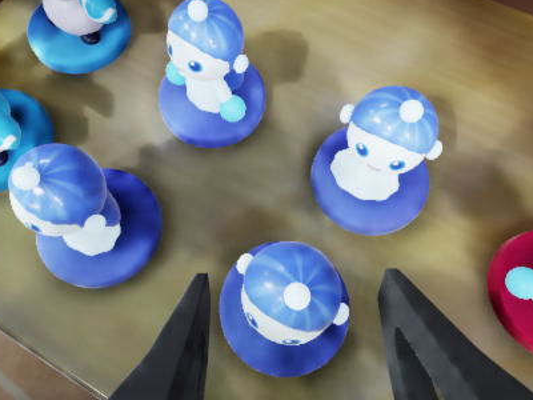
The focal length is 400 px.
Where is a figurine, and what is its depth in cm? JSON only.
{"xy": [92, 30], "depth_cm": 16.9}
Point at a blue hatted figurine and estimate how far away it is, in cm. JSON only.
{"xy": [297, 304], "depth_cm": 8.9}
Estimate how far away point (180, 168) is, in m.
0.16
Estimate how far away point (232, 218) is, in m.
0.15
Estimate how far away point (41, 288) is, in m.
0.14
